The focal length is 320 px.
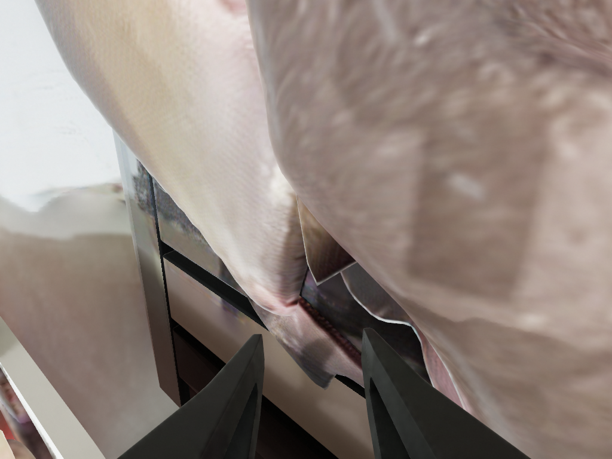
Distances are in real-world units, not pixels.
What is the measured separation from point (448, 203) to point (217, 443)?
0.06m

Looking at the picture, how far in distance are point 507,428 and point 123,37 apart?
199mm

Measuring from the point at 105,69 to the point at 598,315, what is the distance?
21.1cm

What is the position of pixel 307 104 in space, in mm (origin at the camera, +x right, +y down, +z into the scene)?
(0, -28, 71)

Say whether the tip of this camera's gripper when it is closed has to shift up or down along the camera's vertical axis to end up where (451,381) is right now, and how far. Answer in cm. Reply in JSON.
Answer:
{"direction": "down", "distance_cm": 1.8}

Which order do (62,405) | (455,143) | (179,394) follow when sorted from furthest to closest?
1. (179,394)
2. (62,405)
3. (455,143)

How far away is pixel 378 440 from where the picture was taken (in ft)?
0.28

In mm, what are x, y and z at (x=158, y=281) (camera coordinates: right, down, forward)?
(-140, 50, 305)

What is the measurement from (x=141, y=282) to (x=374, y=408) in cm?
30.9

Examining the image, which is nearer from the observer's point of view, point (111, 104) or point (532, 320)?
point (532, 320)

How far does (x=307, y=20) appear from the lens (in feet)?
0.21

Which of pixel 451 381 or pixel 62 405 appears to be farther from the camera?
pixel 62 405

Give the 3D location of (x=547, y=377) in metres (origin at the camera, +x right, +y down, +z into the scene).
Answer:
(0.050, 0.031, 0.067)

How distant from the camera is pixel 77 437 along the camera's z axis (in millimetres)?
133

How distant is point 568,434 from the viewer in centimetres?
7.0

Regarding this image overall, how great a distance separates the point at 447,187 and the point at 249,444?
8.3 centimetres

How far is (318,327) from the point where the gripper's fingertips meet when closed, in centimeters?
7.6

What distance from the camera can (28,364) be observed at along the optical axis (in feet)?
0.52

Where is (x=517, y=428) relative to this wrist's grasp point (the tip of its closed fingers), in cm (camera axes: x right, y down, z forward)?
(5.0, 0.9, -3.0)

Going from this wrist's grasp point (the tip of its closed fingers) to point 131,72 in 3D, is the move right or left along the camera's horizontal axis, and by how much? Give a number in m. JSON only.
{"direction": "left", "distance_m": 0.083}

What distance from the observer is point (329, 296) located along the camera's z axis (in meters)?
0.17

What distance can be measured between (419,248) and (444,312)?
17 mm

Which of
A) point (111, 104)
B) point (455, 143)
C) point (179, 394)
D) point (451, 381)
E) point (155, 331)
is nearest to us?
point (455, 143)

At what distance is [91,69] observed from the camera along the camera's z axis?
0.565ft

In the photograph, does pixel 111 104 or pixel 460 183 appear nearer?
pixel 460 183

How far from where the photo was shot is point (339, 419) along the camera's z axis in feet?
0.68

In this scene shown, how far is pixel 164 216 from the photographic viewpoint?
25.5 centimetres
